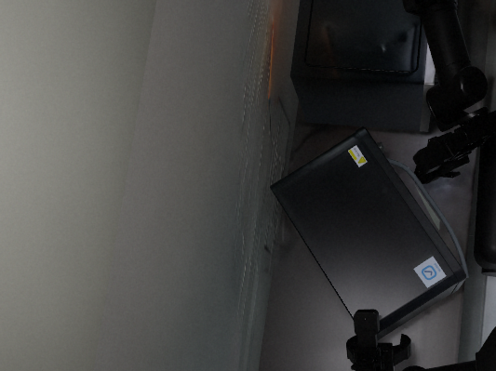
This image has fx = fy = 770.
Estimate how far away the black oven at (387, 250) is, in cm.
174.5
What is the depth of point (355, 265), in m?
1.706
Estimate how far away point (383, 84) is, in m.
1.742
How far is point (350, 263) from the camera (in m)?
1.708
